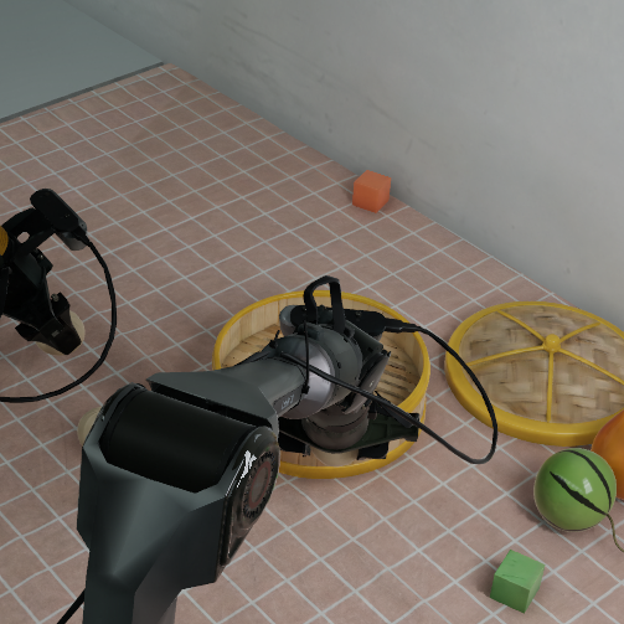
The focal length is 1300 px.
Estimate the camera's range to the surface at x=354, y=71. [feet] No need to be exact. Answer in a sentence. Answer: The surface at x=354, y=71 sits about 5 feet away.
Depth estimate for the orange block at x=374, y=192, please. [feet] No need to be exact. Tell me briefly. Answer: Maybe 5 feet.
From where this photo was taken, how far away is the green cube at x=505, y=589 in feet? No need to be exact. Answer in a sentence. Answer: It's roughly 4 feet from the lens.
Report the depth value at the green toy watermelon at x=567, y=483. [feet] No need to be exact. Answer in a sentence. Answer: That's 4 feet.
